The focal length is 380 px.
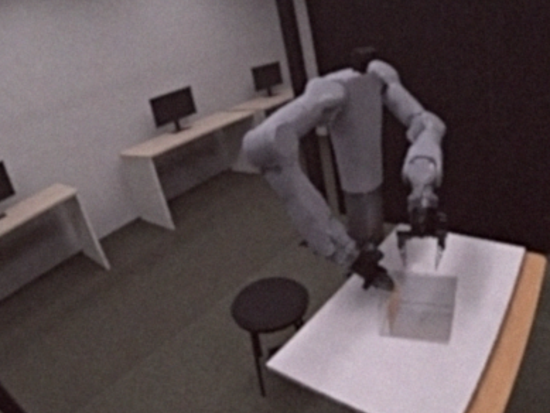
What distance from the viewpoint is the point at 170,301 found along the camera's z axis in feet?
8.109

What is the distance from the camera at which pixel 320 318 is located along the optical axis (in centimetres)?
106.7

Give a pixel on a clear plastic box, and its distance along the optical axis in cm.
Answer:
(414,294), 90.5 cm

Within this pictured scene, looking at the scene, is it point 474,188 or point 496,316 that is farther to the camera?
point 474,188

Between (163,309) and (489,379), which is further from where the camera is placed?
(163,309)

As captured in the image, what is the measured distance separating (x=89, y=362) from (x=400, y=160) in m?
2.403

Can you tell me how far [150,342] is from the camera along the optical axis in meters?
2.117

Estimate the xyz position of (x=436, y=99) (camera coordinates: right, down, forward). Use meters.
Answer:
(0.981, -0.664, 2.145)

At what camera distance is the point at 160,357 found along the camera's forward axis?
1991mm

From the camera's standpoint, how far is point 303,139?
249.3 cm

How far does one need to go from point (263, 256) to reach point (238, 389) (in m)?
1.199

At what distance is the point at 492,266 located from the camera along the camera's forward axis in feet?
3.573

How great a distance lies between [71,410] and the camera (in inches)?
65.93

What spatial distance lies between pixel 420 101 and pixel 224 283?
5.760ft

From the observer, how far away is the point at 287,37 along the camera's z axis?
2201 millimetres

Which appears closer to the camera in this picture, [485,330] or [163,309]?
[485,330]

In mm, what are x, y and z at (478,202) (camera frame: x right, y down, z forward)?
(1305, -34, 2220)

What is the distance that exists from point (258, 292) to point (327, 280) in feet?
2.797
